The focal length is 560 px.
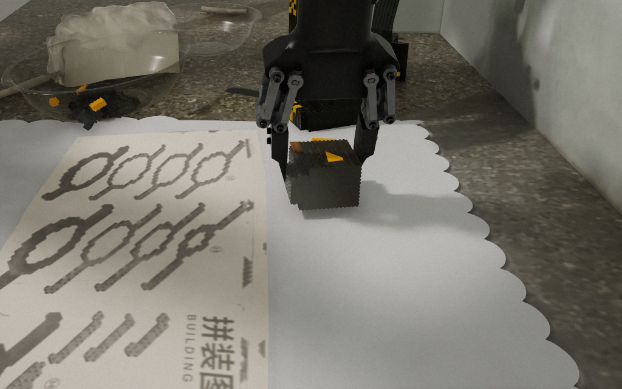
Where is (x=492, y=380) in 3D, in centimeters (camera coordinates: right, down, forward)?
(10.2, 10.4, 31.6)

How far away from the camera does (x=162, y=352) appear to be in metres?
0.32

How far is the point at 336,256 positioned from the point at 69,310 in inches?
7.15

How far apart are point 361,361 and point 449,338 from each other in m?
0.06

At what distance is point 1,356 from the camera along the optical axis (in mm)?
319

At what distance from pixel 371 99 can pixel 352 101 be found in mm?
210

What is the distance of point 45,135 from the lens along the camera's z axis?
57.7cm

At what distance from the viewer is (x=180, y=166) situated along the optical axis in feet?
1.69

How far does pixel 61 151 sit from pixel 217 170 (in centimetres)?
16.2

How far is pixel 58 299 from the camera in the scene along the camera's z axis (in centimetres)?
36.0

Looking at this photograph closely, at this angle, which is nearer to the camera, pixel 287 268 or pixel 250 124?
pixel 287 268

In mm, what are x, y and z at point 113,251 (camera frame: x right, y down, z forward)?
(-142, 41, 405)

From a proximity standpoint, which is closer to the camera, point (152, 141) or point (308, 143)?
point (308, 143)

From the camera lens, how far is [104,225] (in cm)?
43.3

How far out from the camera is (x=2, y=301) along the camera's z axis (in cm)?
35.8

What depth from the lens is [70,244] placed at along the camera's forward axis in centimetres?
41.2

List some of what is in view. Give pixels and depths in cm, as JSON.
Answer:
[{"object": "clear bowl", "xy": [59, 77], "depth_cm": 66.1}, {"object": "crumpled bag", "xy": [131, 28], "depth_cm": 71.9}, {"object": "small black brick cube", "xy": [315, 168], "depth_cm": 43.2}]

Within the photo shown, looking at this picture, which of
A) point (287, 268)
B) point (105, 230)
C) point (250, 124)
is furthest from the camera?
point (250, 124)
